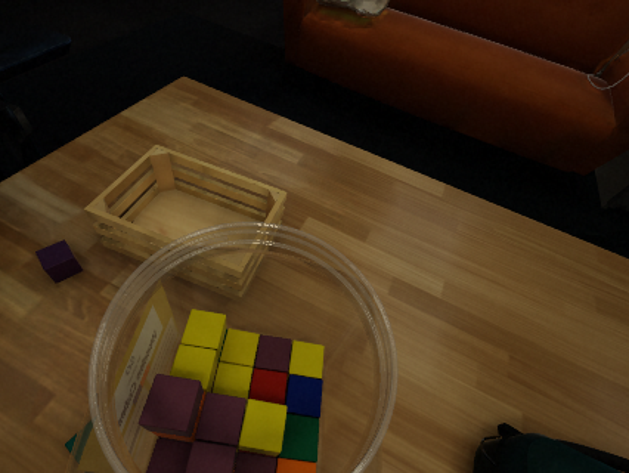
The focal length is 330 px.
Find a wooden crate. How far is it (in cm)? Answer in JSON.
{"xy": [189, 210], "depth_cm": 38.5}
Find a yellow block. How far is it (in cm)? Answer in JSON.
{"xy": [238, 352], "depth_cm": 24.4}
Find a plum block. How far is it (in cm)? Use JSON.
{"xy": [163, 410], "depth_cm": 17.1}
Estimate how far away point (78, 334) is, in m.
0.287
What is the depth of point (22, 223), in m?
0.347
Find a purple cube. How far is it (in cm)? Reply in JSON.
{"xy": [56, 263], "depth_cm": 29.7}
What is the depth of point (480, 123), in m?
1.545
